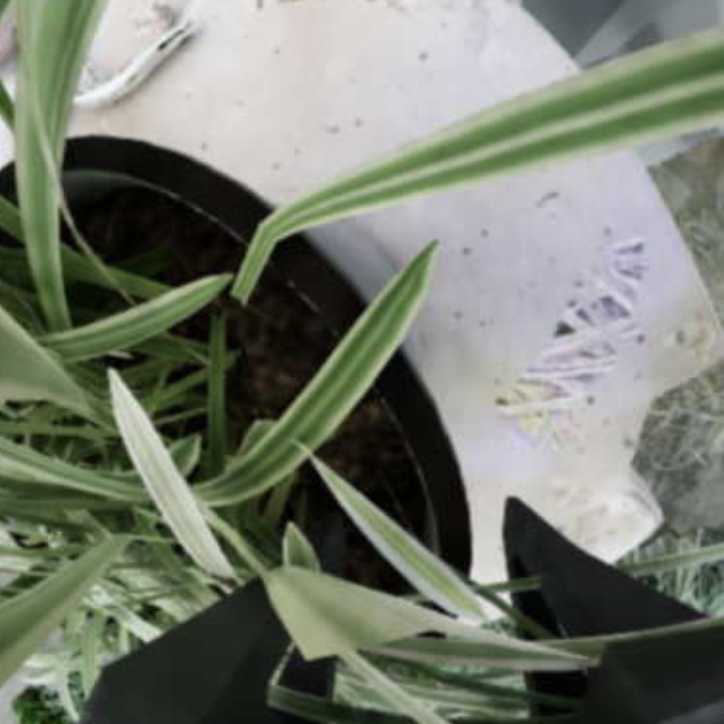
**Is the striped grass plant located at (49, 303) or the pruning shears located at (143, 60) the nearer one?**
the striped grass plant

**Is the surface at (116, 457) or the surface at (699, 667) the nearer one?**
the surface at (699, 667)

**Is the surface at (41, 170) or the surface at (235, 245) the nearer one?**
the surface at (41, 170)

